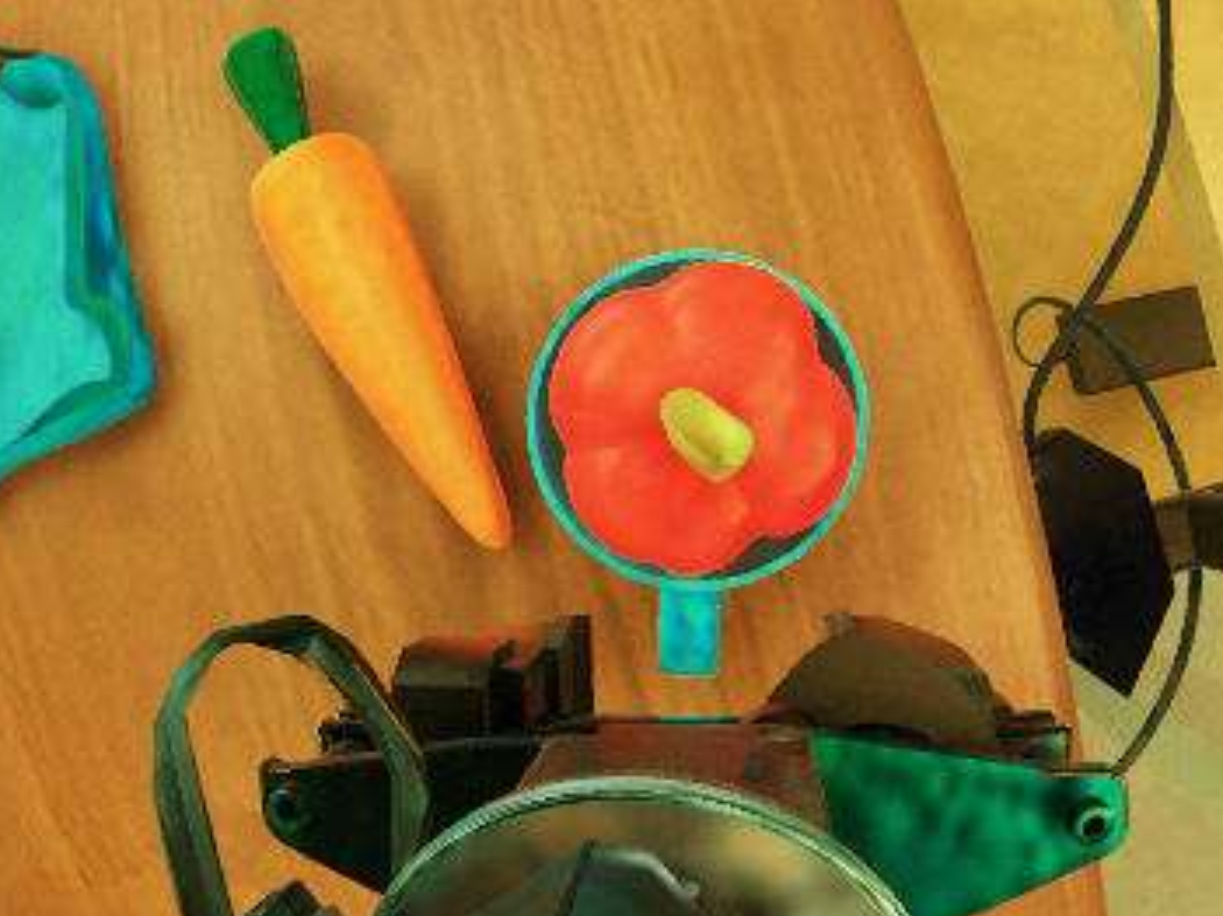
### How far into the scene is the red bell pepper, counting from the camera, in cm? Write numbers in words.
thirteen centimetres

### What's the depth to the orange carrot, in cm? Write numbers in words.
seventeen centimetres

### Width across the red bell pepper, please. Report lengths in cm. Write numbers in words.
four centimetres

